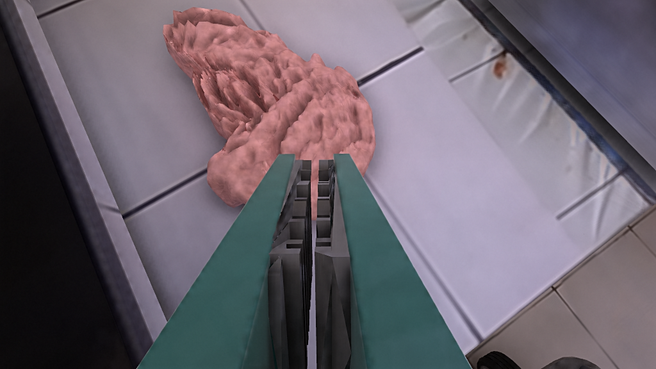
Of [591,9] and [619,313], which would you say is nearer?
[591,9]

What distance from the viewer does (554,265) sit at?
16.8cm

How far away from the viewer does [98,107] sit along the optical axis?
18.9 cm

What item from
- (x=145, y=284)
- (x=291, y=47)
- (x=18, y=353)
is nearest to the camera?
(x=18, y=353)

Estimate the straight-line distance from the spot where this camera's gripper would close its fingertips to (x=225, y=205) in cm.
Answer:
10.7

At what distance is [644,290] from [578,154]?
1.001 metres

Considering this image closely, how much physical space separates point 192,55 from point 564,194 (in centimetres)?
21.7

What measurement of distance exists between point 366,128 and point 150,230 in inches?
4.94

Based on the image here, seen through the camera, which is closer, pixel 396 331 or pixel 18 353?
pixel 396 331

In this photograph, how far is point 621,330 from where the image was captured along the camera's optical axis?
0.813 meters

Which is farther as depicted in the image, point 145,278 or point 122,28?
point 122,28

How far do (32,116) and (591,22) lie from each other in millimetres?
249

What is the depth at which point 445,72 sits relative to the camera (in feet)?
0.660

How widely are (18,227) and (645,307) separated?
4.005ft

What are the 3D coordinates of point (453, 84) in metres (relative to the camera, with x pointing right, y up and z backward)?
(0.079, 0.063, -0.199)

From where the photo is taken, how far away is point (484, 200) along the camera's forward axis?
0.177 m

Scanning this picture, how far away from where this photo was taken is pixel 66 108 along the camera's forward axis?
16.5 cm

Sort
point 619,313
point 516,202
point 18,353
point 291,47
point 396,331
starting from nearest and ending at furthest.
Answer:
1. point 396,331
2. point 18,353
3. point 516,202
4. point 291,47
5. point 619,313

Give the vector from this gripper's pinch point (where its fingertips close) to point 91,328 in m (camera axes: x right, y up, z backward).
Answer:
(-0.068, -0.040, -0.016)

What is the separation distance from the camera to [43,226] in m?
0.105

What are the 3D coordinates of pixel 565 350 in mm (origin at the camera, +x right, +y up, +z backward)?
(597, -417, -797)

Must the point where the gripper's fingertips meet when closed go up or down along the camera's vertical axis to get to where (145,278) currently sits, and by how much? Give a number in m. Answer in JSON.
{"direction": "down", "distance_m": 0.040}

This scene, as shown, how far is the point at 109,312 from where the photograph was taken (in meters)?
0.098

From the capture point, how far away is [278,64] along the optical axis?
0.524 ft

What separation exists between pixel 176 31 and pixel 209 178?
0.084 metres

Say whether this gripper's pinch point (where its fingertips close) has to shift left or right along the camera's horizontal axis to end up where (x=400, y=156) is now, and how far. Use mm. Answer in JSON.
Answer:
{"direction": "right", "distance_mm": 45}

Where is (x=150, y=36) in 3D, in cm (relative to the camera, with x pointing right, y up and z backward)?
(-11.4, 9.5, -20.4)
